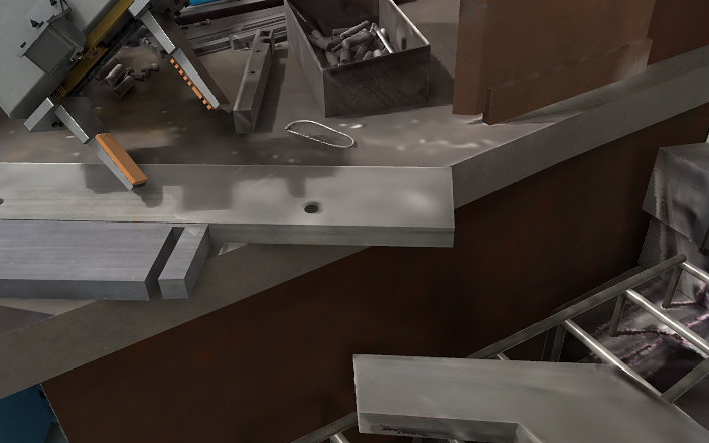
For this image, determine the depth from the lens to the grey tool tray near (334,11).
0.653 meters.
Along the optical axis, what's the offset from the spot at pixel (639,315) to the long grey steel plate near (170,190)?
-0.176 meters.
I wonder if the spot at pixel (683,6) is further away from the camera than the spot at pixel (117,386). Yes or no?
Yes.
